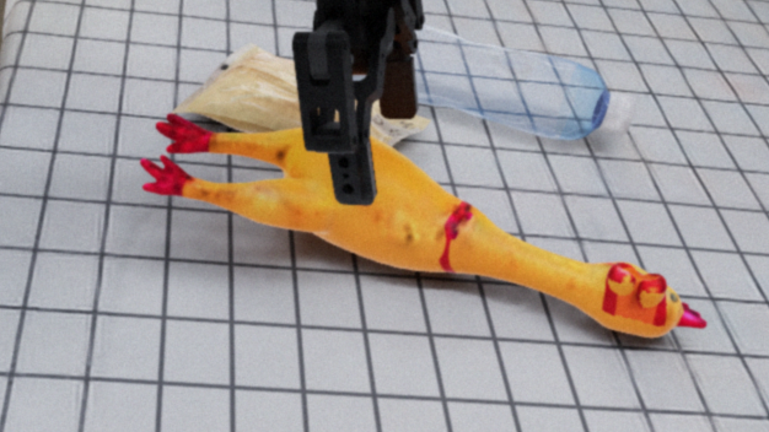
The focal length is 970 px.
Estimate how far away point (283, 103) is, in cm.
64.9
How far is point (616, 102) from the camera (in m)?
0.684
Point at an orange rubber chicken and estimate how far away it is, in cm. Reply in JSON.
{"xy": [442, 235], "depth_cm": 55.4}
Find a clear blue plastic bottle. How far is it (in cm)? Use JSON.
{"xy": [547, 95], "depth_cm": 67.5}
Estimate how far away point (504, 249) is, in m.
0.561
